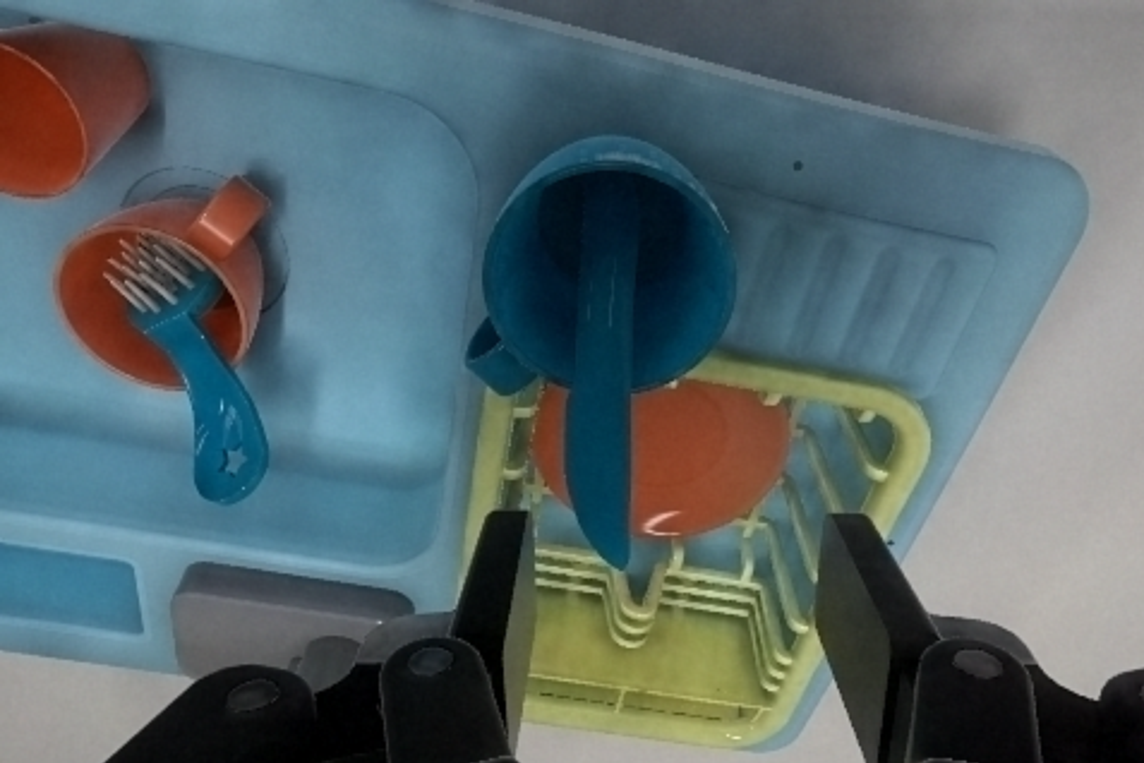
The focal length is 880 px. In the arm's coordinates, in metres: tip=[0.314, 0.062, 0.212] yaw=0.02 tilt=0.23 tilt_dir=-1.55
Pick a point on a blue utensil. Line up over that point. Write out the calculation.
Blue utensil: pixel (610, 430)
Going straight down, the gripper lands at: (649, 259)
Error right in the image ~ -0.011 m
Error up in the image ~ -0.023 m
Image right, in the arm's axes = (cos(yaw), sin(yaw)) = (cos(0.02), sin(0.02)) = (1.000, 0.020)
Image up, in the arm's axes = (-sin(yaw), cos(yaw)) = (-0.020, 1.000)
Move = error right * image right + error up * image up = -0.011 * (1.000, 0.020) + (-0.023) * (-0.020, 1.000) = (-0.011, -0.023) m
Goal = tip + move = (0.314, 0.062) + (-0.011, -0.023) = (0.303, 0.039) m
Length of the move = sqrt((-0.011)**2 + (-0.023)**2) = 0.025 m
Lined up already (within 0.02 m)? 0.025 >= 0.02, so no
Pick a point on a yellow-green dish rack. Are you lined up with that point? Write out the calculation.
Yellow-green dish rack: pixel (636, 651)
Going straight down, the gripper lands at: (649, 259)
Error right in the image ~ -0.002 m
Error up in the image ~ -0.179 m
Image right, in the arm's axes = (cos(yaw), sin(yaw)) = (cos(0.02), sin(0.02)) = (1.000, 0.020)
Image up, in the arm's axes = (-sin(yaw), cos(yaw)) = (-0.020, 1.000)
Move = error right * image right + error up * image up = -0.002 * (1.000, 0.020) + (-0.179) * (-0.020, 1.000) = (0.002, -0.179) m
Goal = tip + move = (0.314, 0.062) + (0.002, -0.179) = (0.316, -0.117) m
Length of the move = sqrt(0.002**2 + (-0.179)**2) = 0.179 m
Lined up (within 0.02 m)? 0.179 >= 0.02, so no
